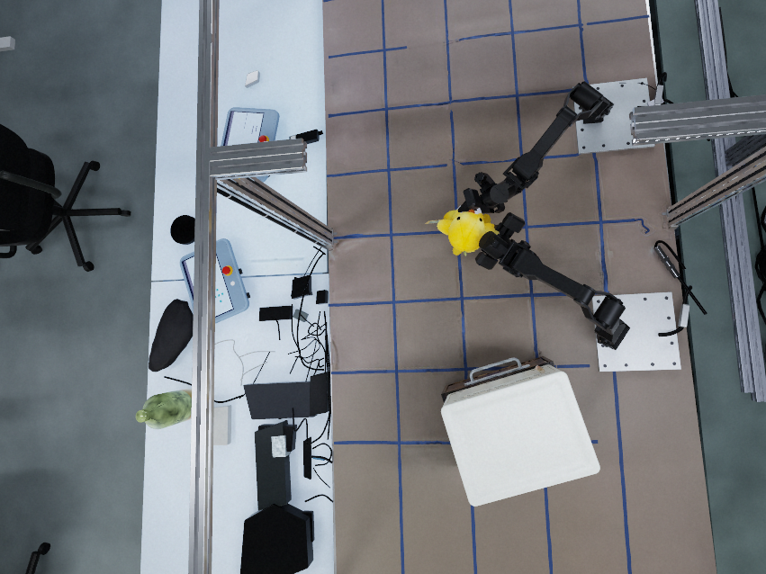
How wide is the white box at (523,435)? About 0.33 m.
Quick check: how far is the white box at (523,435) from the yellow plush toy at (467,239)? About 0.56 m.
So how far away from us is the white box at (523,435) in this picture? About 1.24 m.
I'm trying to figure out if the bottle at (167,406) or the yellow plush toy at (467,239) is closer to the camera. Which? The yellow plush toy.
